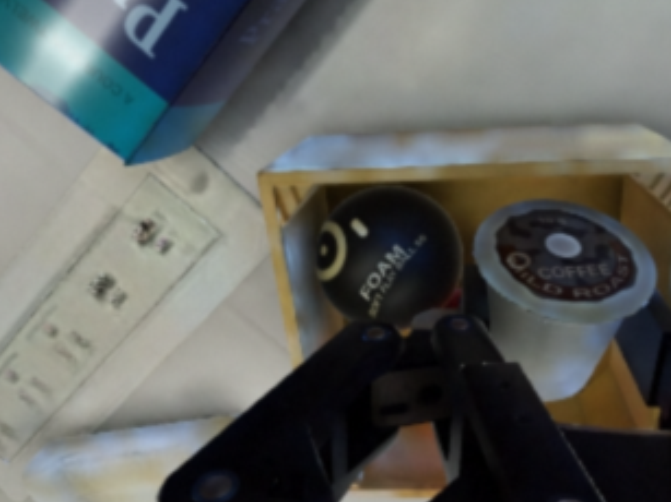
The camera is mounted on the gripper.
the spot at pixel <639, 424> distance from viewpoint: 7.5 inches
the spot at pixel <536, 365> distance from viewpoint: 5.7 inches
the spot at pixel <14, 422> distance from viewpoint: 12.7 inches
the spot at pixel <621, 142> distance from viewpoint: 6.4 inches
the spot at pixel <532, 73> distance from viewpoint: 7.8 inches
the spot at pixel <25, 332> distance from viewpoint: 11.7 inches
